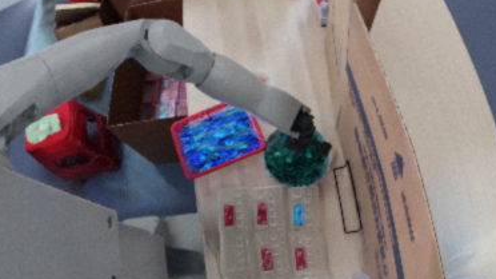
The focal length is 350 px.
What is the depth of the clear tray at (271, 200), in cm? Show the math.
Real size ≈ 15.4 cm
Opposite edges: (266, 185), (270, 229)
Apparent size = √((270 - 266)² + (229 - 185)²) = 44 px
Distance = focal length · real size / apparent size = 350 · 15.4 / 44 = 122.5 cm
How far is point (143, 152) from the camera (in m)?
1.826
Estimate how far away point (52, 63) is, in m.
0.499
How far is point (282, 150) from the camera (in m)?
1.242
